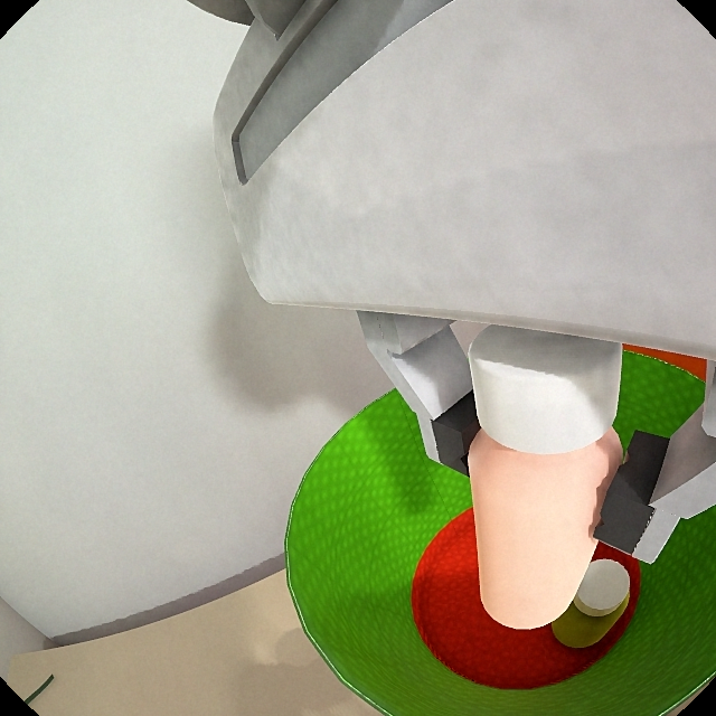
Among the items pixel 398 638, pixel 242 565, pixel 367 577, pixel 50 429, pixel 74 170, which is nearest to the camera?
pixel 398 638

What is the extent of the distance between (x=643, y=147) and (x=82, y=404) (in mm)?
511

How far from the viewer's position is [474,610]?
0.794 ft

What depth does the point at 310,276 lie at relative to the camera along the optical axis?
2.81 inches

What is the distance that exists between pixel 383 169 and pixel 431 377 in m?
0.050

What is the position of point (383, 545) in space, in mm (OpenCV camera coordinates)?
(24, 176, 276)

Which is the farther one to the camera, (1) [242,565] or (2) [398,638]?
(1) [242,565]

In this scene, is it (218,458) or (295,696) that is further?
(218,458)

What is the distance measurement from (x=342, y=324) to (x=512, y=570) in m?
0.456

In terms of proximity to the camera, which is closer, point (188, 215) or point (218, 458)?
point (188, 215)

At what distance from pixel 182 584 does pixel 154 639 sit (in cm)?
19.1

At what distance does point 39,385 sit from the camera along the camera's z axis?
0.296 metres

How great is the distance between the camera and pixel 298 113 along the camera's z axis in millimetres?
51

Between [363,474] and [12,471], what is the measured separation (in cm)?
52.4

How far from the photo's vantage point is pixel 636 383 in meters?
0.236

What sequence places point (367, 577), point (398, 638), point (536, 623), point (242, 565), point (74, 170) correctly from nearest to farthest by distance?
point (536, 623), point (398, 638), point (367, 577), point (74, 170), point (242, 565)

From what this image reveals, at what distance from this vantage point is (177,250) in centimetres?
36.5

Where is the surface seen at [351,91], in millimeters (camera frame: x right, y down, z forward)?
(-1, -37, 36)

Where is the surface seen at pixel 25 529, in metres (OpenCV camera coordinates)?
(-0.542, 0.280, 0.285)

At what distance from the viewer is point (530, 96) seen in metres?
0.020

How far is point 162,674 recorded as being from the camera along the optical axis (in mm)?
210

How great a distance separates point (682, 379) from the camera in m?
0.183

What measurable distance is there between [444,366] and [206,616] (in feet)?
1.459
